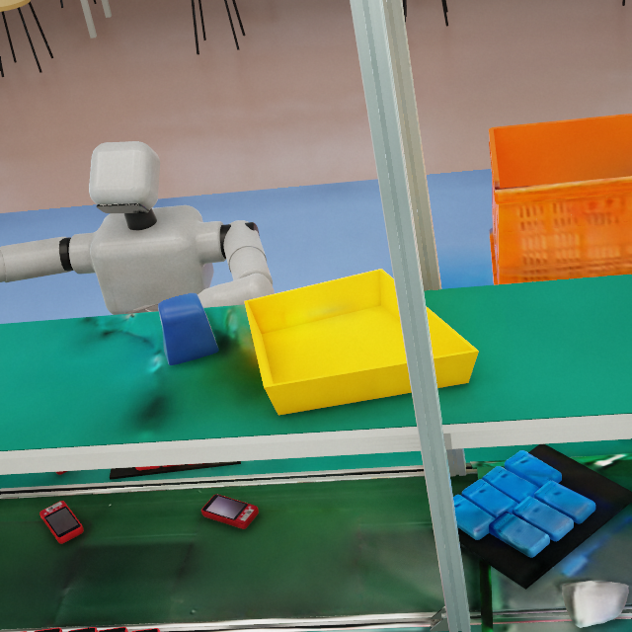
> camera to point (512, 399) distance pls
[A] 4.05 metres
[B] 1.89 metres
B
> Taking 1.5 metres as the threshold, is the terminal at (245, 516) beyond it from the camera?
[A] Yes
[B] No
A
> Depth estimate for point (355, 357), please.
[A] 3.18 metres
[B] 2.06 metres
B
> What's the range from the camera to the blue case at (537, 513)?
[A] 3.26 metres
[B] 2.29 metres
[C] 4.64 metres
B
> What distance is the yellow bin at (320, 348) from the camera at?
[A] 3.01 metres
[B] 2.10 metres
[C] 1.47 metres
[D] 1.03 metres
B
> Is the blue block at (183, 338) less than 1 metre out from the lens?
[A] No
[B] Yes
A
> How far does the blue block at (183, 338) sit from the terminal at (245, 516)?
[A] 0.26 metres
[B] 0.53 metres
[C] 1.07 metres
B
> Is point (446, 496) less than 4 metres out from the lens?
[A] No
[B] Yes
B
